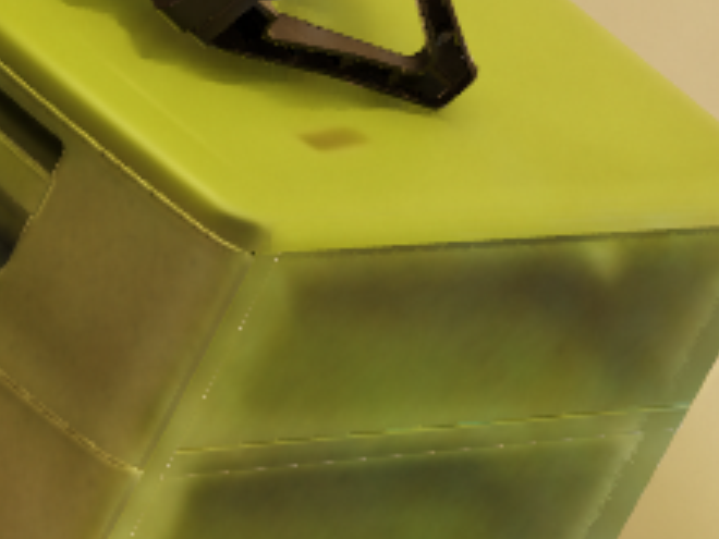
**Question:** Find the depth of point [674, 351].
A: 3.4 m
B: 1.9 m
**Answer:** B

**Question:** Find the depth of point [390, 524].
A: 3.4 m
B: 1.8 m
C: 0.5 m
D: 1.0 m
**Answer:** B

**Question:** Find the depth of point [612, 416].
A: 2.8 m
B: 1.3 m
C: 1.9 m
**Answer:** C

